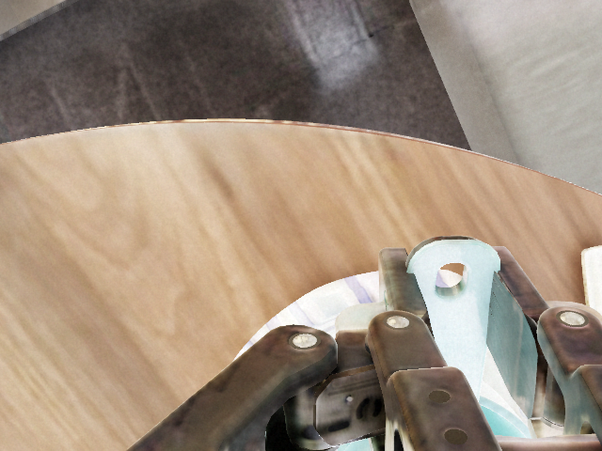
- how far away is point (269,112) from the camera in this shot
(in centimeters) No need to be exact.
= 130
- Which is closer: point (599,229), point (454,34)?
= point (599,229)
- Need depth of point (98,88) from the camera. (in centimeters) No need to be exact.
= 129
